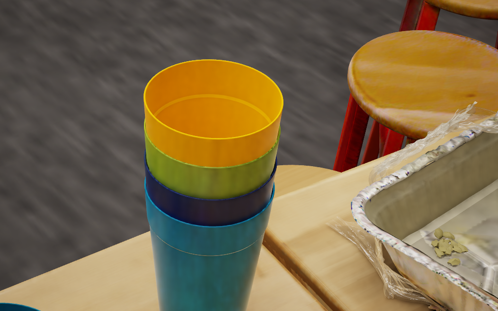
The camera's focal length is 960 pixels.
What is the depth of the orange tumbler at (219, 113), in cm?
68.0
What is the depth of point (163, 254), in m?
0.70
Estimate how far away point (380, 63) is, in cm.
155.0
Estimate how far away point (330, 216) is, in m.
0.91
